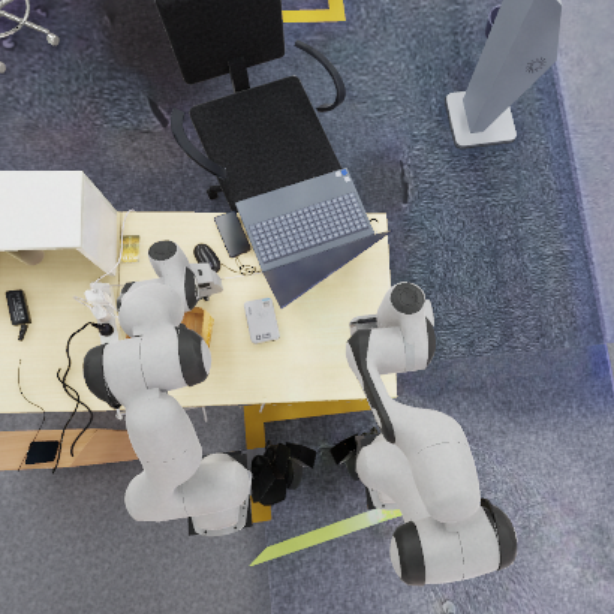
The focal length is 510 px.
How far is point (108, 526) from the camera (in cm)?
205.3
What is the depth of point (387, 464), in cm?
111.2
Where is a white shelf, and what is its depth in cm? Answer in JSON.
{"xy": [77, 225], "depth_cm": 128.7}
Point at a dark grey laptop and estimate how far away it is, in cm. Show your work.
Position in the image: (294, 223)
Edges: (256, 257), (355, 188)
Size in the image = √((355 − 256)² + (257 − 188)²) = 121 px
Actual size ≈ 39.2 cm
Distance from the camera = focal length × actual size ÷ size in the image = 510 × 39.2 ÷ 121 = 165.2 cm
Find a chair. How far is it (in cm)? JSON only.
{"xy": [276, 120], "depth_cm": 196.5}
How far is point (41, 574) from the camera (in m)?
1.991
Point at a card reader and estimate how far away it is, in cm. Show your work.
Position in the image: (259, 328)
Edges: (257, 299), (266, 342)
Size in the image = √((266 − 257)² + (342 − 299)²) = 44 px
Actual size ≈ 13.6 cm
Distance from the camera = focal length × actual size ÷ size in the image = 510 × 13.6 ÷ 44 = 157.6 cm
